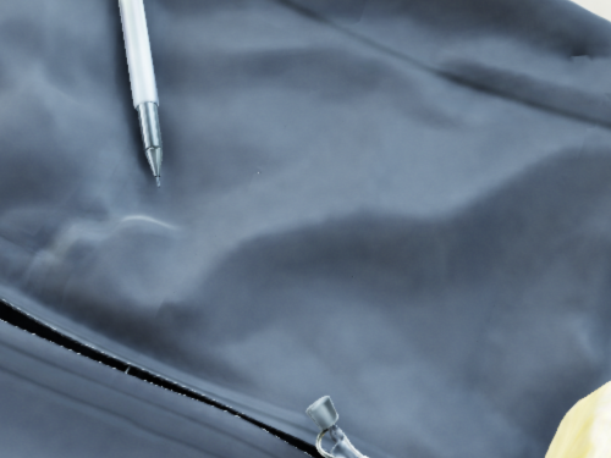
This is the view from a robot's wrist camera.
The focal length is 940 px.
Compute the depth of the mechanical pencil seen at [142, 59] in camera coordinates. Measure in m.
It's about 0.366 meters away.
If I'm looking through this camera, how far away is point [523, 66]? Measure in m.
Roughly 0.378 meters.
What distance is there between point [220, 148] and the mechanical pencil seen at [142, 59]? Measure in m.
Approximately 0.047 meters.
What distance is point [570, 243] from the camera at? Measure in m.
0.365 meters from the camera.
